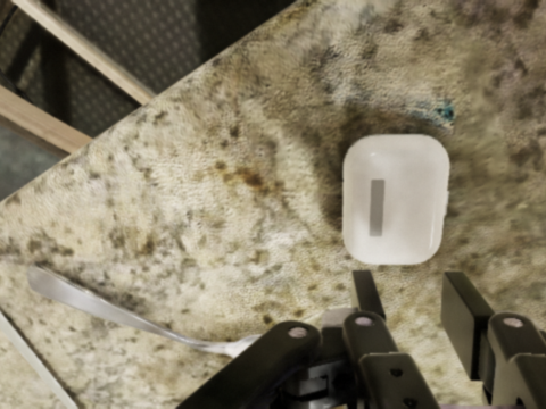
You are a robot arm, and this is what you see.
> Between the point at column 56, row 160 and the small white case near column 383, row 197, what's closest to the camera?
The small white case near column 383, row 197
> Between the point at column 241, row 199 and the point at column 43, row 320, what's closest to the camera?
The point at column 241, row 199
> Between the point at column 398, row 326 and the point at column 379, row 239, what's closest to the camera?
The point at column 379, row 239
